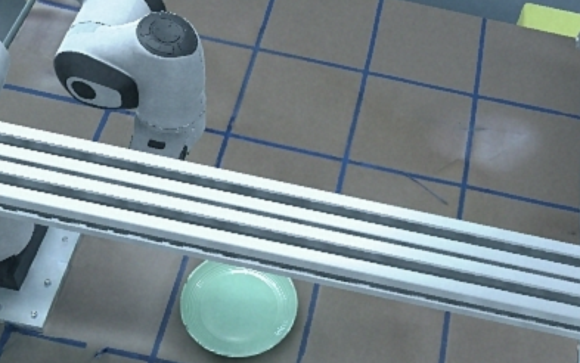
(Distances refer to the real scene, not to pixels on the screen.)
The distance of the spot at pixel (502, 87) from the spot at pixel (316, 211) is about 137 centimetres.
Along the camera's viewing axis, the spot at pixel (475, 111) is 192 centimetres out.
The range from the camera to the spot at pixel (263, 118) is 187 centimetres.
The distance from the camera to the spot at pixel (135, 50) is 108 centimetres.
